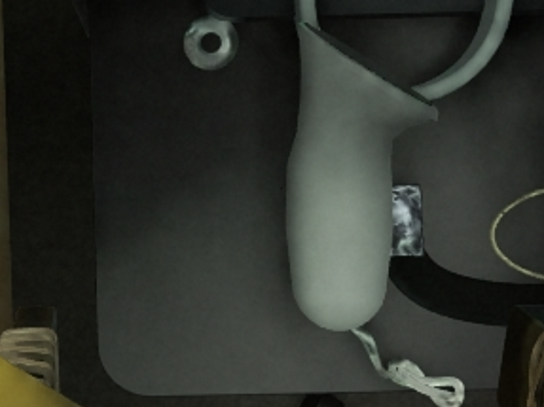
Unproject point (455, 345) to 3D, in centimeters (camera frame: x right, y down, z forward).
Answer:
(7.3, 5.8, 35.5)

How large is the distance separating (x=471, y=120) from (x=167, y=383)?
0.527 ft

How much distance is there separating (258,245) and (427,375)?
8.7 cm

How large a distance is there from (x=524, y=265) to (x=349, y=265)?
0.09 m

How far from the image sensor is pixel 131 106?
0.33 metres

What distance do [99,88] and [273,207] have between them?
8.4 centimetres

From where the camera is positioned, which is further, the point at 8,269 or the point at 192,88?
the point at 192,88

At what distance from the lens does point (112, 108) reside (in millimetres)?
328

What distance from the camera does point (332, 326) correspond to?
0.32 m

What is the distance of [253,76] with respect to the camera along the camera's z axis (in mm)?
336

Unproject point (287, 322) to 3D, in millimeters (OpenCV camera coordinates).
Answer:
(6, 48, 344)

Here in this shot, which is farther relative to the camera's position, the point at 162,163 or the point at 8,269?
the point at 162,163

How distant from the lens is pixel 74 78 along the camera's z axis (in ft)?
3.82

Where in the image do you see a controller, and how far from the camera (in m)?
(336,243), 0.302 m

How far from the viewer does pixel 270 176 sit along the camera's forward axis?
1.114 feet

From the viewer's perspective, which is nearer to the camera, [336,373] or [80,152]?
[336,373]

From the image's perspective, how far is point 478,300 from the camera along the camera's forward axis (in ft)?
1.16

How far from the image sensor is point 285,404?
4.107 ft
